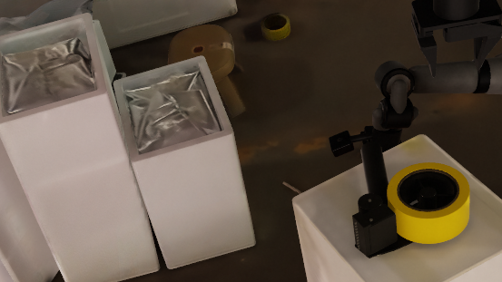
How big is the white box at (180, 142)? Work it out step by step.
Real span ≈ 39.8 cm
Opposite edges: (159, 68), (199, 207)
Apparent span = √((199 - 159)² + (207 - 68)²) = 145 px
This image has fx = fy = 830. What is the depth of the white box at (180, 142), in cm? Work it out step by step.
Distance from the camera = focal length × real span / apparent span = 830 × 39.8 / 145 = 227.8 cm
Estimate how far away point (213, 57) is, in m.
2.62
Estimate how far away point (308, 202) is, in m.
1.18
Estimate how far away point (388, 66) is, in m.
1.54
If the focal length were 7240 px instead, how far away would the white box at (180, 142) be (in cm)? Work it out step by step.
Distance from the camera = focal length × real span / apparent span = 7240 × 39.8 / 145 = 1987.3 cm
